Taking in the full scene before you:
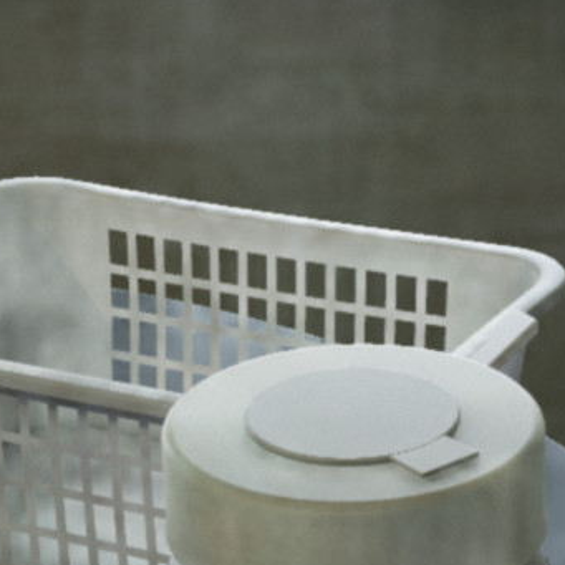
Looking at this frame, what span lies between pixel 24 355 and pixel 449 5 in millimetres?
556

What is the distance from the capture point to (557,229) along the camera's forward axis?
1697 millimetres

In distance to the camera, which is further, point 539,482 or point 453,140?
point 453,140

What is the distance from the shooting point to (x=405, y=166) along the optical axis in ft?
5.51

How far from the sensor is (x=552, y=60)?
1652mm

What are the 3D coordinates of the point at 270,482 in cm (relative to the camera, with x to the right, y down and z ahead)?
(-0.3, 5.3, 67.0)

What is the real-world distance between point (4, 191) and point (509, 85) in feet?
1.88

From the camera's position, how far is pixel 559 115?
5.467 feet

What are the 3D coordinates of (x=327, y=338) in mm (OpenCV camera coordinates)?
(20, 25, 1119)

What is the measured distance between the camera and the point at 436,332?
1.73 meters

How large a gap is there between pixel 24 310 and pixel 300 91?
0.52m

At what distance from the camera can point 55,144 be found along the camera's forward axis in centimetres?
167.1

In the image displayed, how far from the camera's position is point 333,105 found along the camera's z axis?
5.454ft

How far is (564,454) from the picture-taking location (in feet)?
3.75

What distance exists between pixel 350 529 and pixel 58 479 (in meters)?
0.35

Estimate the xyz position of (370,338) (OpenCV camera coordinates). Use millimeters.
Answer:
(59, 38, 1726)

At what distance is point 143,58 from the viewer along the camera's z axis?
5.411 ft

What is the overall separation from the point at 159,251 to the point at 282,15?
52.2 cm

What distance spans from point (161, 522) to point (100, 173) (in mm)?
615
